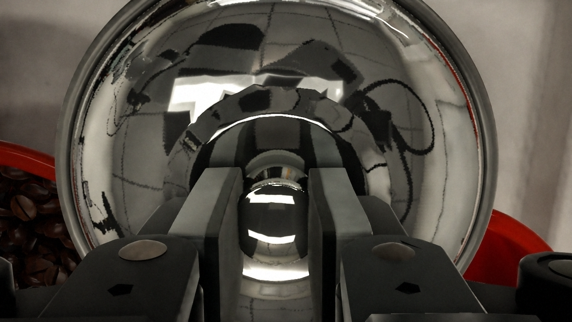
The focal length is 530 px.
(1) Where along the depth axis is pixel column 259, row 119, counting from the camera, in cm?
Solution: Roughly 10.1 centimeters
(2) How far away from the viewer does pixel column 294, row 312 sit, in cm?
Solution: Roughly 11.5 centimeters
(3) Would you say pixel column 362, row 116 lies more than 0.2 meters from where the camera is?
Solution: No
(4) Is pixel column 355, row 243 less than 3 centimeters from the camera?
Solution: No
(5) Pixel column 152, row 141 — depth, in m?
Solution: Roughly 0.104 meters
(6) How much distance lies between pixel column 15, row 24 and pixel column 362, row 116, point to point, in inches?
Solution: Roughly 6.3 inches
